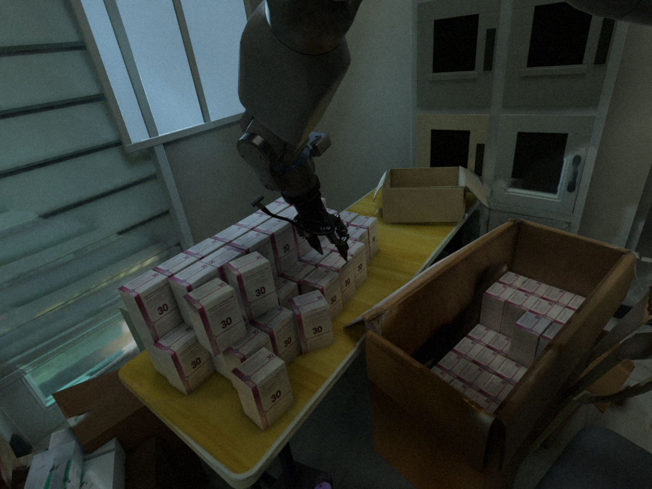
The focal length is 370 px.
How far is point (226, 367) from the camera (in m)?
0.625
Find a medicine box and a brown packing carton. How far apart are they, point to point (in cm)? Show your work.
Medicine box: pixel (254, 274), depth ≈ 60.4 cm
Brown packing carton: pixel (425, 449), depth ≈ 62.1 cm
Offset across the image ≈ 41.2 cm
Depth offset = 62.1 - 60.4 = 1.7 cm
Total distance = sqrt(offset across the image^2 + depth offset^2) = sqrt(41.2^2 + 1.7^2) = 41.2 cm
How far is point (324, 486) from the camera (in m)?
0.833
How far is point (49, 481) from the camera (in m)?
0.743
